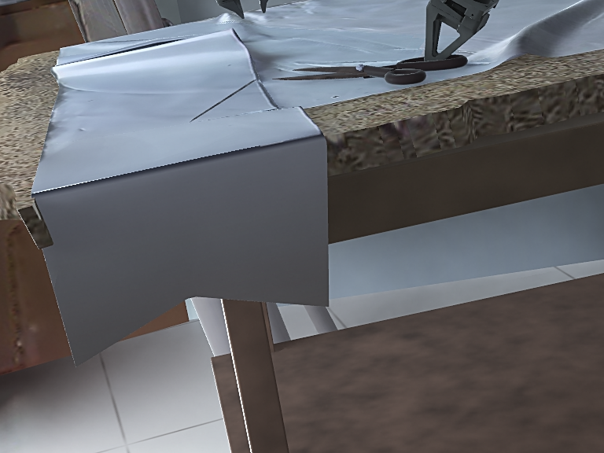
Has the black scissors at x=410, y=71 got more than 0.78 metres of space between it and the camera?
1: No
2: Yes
2
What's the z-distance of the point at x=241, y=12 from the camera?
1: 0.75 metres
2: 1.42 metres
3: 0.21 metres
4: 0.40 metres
2
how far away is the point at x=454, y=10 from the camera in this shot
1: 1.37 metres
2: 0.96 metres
1
